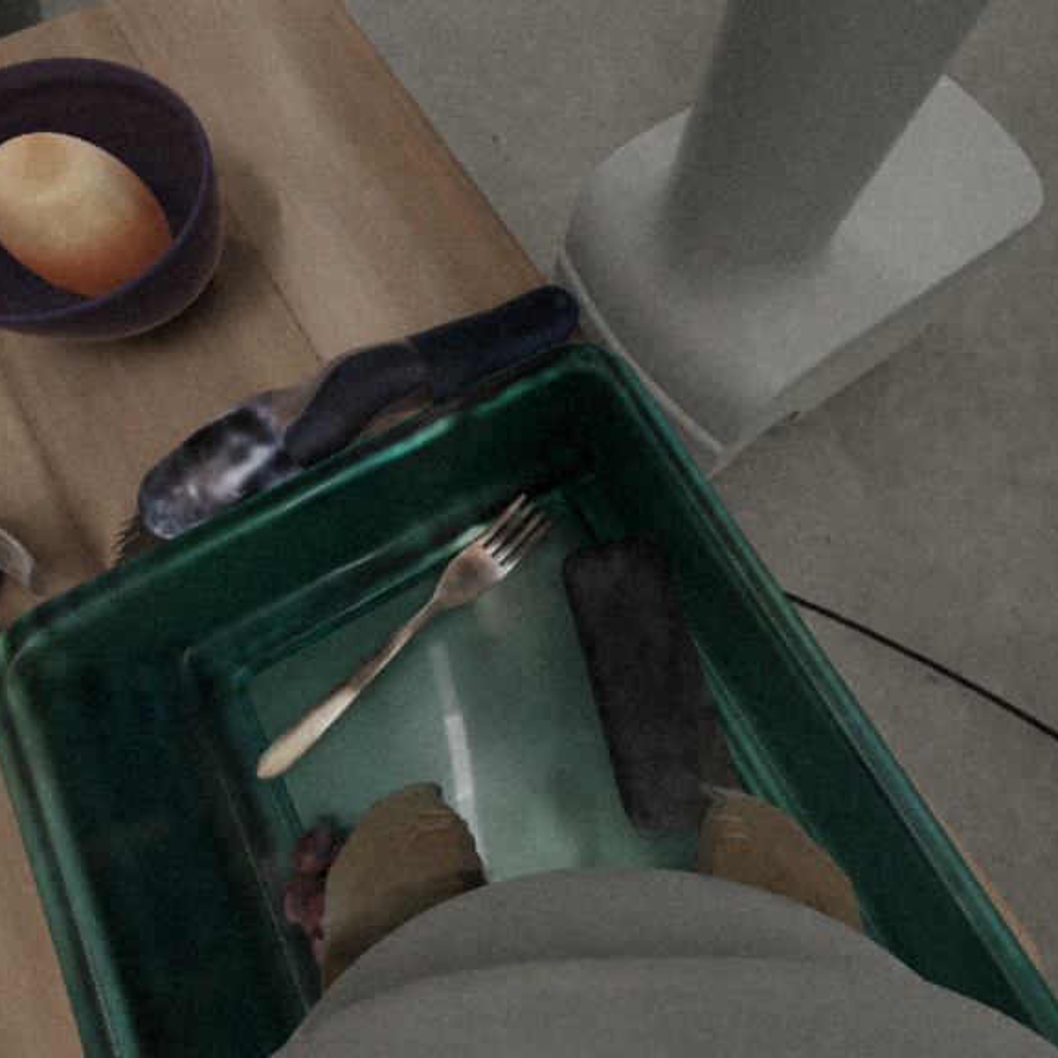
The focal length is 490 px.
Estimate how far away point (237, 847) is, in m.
0.224
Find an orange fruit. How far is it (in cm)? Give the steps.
Pixel: (103, 210)
Opposite edges: (19, 260), (119, 160)
Apparent size = √((119 - 19)² + (260 - 160)²) = 141 px
Real size ≈ 6.9 cm
Depth = focal length · real size / apparent size = 490 · 6.9 / 141 = 24.0 cm
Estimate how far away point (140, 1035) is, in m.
0.157
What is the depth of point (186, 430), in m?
0.276
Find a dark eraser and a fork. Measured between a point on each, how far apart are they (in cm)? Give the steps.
Dark eraser: pixel (662, 765), depth ≈ 21.0 cm
Fork: pixel (482, 566), depth ≈ 25.6 cm
Offset across the image ≈ 11.6 cm
Depth offset = 25.6 - 21.0 = 4.6 cm
Total distance = √(offset across the image² + depth offset²) = √(11.6² + 4.6²) = 12.5 cm
